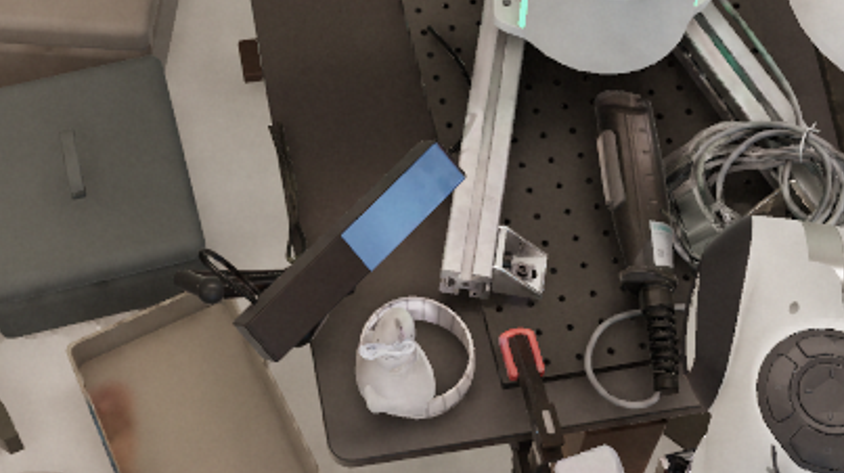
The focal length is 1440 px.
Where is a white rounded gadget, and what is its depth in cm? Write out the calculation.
Location: (415, 392)
Opposite edges: (415, 297), (415, 418)
Size in pixels = 418 − 297 = 121 px
Physical size ≈ 9.7 cm
Distance from the camera = focal length × physical size ÷ size in pixels = 1440 × 9.7 ÷ 121 = 115.4 cm
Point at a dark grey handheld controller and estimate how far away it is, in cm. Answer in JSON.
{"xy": [646, 248], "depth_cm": 113.2}
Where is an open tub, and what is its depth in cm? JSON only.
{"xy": [216, 444], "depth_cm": 179.2}
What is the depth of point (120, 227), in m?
1.902
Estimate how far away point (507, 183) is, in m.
1.211
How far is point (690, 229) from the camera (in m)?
1.144
